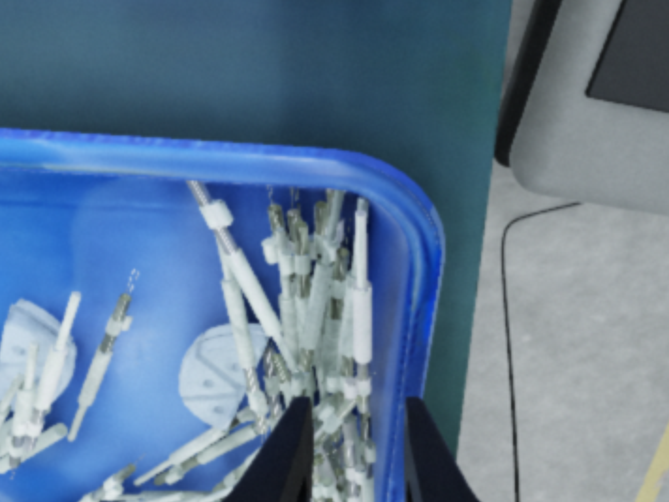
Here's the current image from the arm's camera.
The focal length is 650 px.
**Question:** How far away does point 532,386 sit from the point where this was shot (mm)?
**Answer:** 1194

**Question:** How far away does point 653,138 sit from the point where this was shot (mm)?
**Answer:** 699

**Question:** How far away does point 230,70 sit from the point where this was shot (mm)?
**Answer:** 152

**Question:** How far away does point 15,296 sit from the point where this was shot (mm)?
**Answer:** 191

